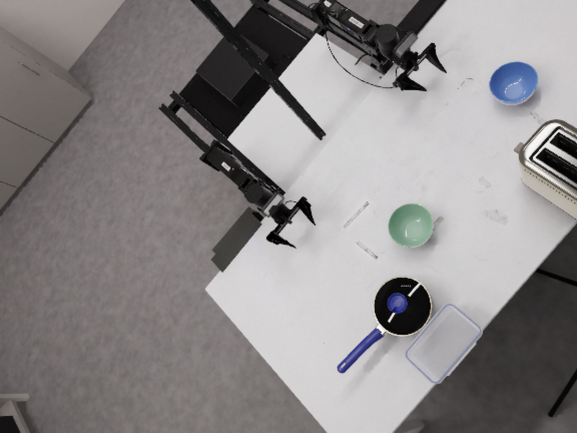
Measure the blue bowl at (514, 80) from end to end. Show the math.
True size ≈ 13.6 cm
Edges: (496, 99), (530, 65)
Apparent size = √((530 - 496)² + (99 - 65)²) = 48 px
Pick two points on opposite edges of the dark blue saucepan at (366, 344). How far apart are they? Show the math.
True size ≈ 16.5 cm
Edges: (339, 372), (382, 329)
Apparent size = √((382 - 339)² + (372 - 329)²) = 61 px
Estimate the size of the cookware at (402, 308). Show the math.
True size ≈ 16.1 cm
Edges: (402, 275), (402, 336)
Apparent size = 336 - 275 = 61 px
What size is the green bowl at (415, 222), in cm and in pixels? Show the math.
True size ≈ 13.0 cm
Edges: (387, 225), (433, 225)
Apparent size = 433 - 387 = 46 px
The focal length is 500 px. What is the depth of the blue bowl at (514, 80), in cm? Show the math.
Distance = focal length × true size / apparent size = 500 × 13.6 / 48 = 141.7 cm
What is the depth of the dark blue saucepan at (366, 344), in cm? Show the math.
Distance = focal length × true size / apparent size = 500 × 16.5 / 61 = 135.2 cm
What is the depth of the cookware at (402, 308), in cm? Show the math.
Distance = focal length × true size / apparent size = 500 × 16.1 / 61 = 132.0 cm
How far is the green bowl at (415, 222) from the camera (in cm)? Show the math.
Distance = focal length × true size / apparent size = 500 × 13.0 / 46 = 141.3 cm
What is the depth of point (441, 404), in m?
2.012
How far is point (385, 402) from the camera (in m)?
1.376
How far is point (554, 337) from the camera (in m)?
1.921
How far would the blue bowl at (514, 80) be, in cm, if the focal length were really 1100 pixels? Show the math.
Distance = focal length × true size / apparent size = 1100 × 13.6 / 48 = 311.7 cm
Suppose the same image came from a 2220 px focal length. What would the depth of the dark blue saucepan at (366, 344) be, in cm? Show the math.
Distance = focal length × true size / apparent size = 2220 × 16.5 / 61 = 600.5 cm
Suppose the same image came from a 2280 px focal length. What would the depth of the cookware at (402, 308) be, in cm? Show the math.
Distance = focal length × true size / apparent size = 2280 × 16.1 / 61 = 601.8 cm
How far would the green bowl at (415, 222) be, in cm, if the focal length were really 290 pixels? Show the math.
Distance = focal length × true size / apparent size = 290 × 13.0 / 46 = 82.0 cm
